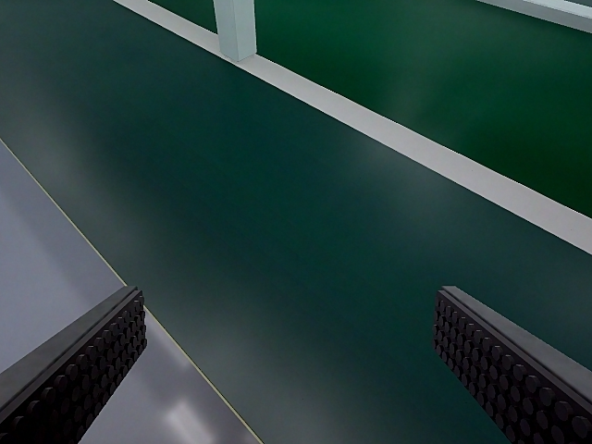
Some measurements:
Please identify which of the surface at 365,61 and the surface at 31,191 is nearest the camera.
The surface at 365,61.
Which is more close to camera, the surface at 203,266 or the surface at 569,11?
The surface at 203,266.
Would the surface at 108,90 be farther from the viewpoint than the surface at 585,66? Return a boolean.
False
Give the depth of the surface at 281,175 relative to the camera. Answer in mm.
~375 mm.
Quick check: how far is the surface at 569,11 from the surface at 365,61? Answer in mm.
~373 mm.
